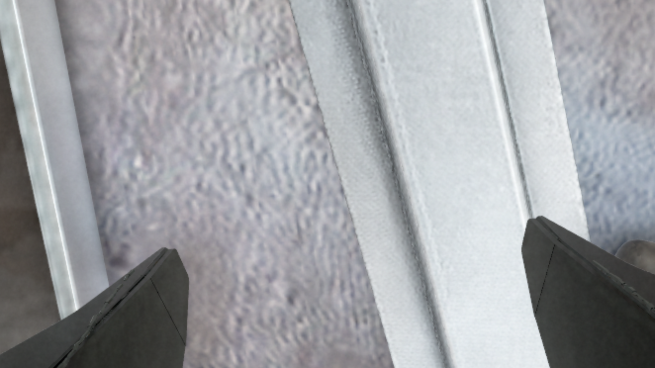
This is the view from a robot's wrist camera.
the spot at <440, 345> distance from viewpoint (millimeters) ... 306
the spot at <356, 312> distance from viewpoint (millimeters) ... 305
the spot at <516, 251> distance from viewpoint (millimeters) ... 286
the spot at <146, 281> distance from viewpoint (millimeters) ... 129
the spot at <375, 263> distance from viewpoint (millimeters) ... 297
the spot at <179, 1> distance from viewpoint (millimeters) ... 272
